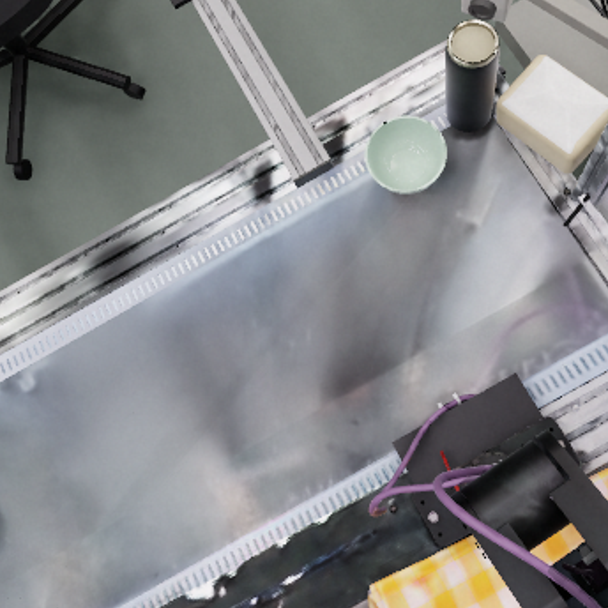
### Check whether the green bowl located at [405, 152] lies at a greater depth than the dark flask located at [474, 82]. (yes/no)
yes

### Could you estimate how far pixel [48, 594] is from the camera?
~1053 millimeters

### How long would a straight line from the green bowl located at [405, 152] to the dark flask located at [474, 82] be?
~182 millimeters

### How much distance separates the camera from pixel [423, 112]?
~1074 millimeters

